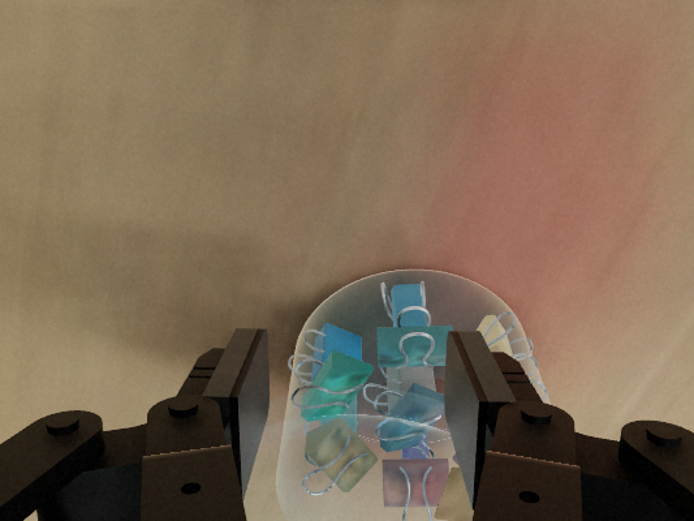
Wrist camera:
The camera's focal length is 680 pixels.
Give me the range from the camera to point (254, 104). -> 216 millimetres
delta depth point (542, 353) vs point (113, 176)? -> 37 millimetres
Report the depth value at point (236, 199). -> 234 millimetres
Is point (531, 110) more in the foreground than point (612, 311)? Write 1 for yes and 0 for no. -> 1
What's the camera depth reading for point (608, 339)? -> 263 millimetres
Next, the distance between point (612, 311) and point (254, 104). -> 151 millimetres
